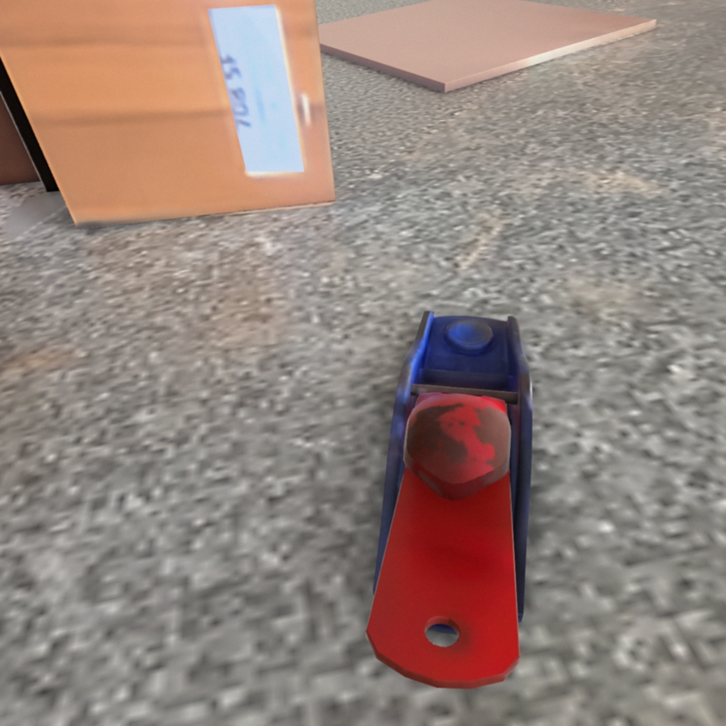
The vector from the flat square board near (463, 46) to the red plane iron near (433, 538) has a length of 61.7cm.
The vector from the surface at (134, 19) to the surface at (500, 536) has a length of 30.0cm.
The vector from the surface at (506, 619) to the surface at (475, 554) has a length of 1.9cm.
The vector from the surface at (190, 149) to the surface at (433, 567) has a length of 28.7cm.
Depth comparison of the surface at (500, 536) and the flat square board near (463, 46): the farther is the flat square board near (463, 46).
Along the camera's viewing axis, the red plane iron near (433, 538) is 14.0cm out.
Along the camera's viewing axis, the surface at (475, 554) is 13.5cm out.
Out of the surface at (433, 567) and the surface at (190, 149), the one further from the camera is the surface at (190, 149).
